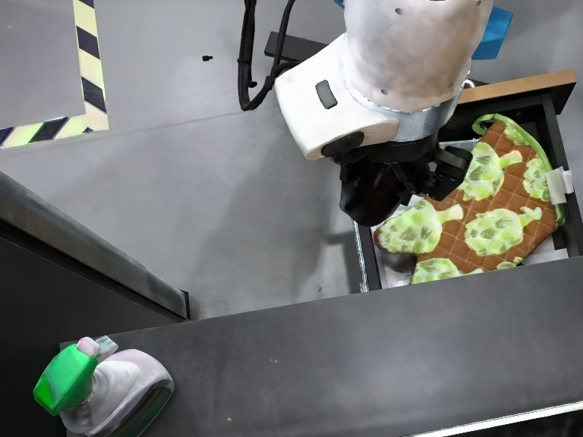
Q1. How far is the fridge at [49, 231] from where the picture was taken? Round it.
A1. 1.08 m

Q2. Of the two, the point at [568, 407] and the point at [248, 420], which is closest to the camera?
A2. The point at [568, 407]

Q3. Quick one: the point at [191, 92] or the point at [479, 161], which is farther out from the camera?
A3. The point at [191, 92]

